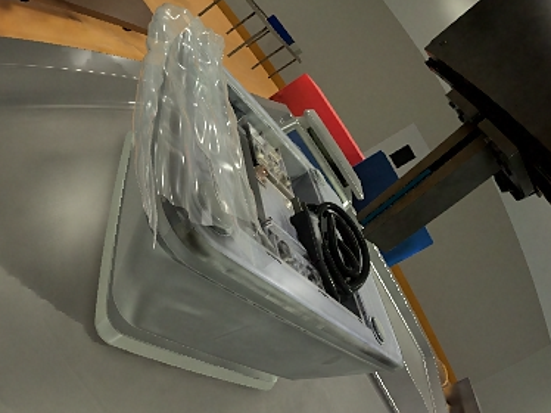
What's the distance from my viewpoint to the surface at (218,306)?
7 inches

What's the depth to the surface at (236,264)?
6 inches

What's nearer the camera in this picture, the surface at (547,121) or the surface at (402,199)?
the surface at (547,121)

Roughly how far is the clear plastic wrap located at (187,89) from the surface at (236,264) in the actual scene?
4 inches

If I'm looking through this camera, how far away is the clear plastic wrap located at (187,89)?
7 inches

